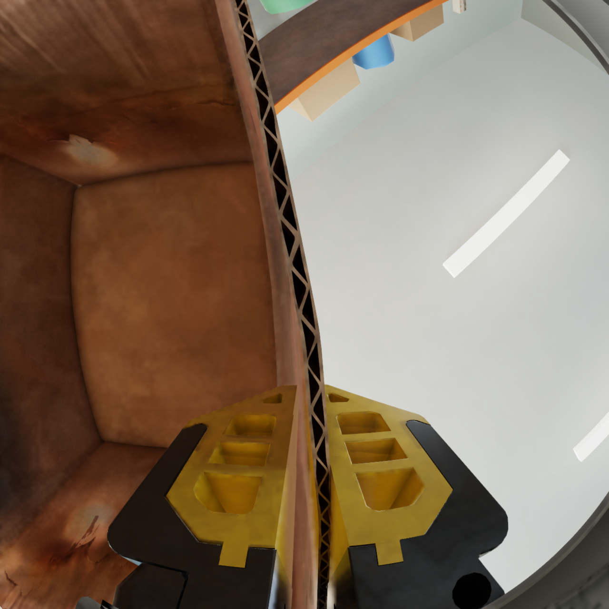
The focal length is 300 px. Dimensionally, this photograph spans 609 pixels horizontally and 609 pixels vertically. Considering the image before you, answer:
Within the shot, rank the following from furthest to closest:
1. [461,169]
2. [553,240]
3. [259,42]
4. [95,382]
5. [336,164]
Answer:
[336,164] → [461,169] → [553,240] → [259,42] → [95,382]

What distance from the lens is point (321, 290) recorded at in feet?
5.810

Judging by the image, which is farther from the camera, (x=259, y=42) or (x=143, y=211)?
(x=259, y=42)

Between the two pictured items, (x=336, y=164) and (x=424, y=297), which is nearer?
(x=424, y=297)

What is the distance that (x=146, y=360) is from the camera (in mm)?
368

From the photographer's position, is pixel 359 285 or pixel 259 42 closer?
pixel 259 42

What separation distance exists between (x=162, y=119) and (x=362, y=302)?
1.534m

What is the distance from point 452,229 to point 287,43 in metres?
1.279

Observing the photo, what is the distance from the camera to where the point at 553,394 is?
46.90 inches

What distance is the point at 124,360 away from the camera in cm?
36.6

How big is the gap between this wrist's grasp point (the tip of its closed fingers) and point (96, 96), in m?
0.269

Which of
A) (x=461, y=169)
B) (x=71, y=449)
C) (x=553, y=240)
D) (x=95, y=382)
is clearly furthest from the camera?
(x=461, y=169)

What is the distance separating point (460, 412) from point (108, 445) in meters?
1.595

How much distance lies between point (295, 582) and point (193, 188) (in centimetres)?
42.5

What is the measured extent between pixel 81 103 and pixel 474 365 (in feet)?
5.686

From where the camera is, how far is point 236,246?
0.362 metres

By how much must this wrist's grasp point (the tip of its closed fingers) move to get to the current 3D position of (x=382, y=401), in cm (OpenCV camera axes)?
(43.6, 51.2, 147.1)

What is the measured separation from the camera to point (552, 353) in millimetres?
1224

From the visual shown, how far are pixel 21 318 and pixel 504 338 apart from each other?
5.944 feet

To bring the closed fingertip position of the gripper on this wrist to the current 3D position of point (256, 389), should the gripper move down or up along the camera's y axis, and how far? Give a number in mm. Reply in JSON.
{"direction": "down", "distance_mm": 83}

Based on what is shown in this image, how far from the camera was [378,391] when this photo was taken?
1579mm

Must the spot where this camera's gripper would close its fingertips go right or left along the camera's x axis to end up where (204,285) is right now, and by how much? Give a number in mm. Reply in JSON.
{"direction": "left", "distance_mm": 128}

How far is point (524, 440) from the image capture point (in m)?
1.222

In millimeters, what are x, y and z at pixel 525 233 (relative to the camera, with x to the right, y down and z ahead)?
(1266, -406, 1344)

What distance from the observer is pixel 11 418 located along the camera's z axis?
0.206 m

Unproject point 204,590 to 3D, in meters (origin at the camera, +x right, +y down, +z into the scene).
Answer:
(-0.012, 0.034, 0.022)

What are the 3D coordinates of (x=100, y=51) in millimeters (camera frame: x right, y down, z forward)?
(-133, -165, 109)
